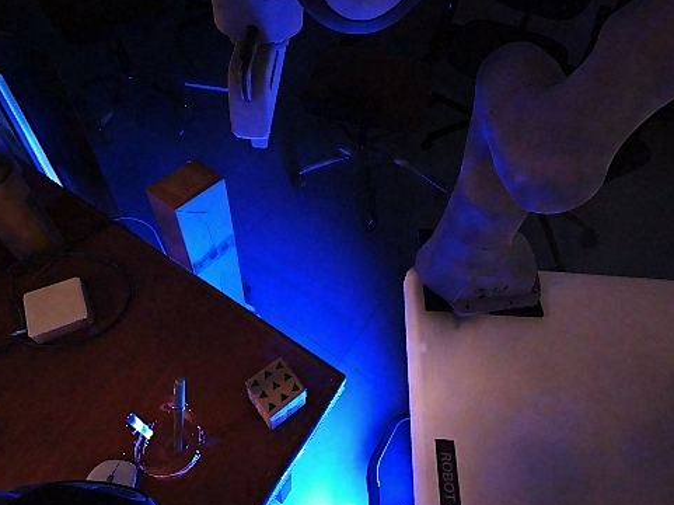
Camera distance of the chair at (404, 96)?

61.2 inches.

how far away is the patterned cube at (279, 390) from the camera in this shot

22.6 inches.

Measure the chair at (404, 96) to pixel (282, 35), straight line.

49.3 inches.

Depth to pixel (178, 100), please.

80.3 inches.

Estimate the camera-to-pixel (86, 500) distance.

12.2 inches.

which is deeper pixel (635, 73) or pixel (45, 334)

Pixel (45, 334).

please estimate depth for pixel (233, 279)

42.3 inches.

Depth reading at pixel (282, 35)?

15.7 inches.

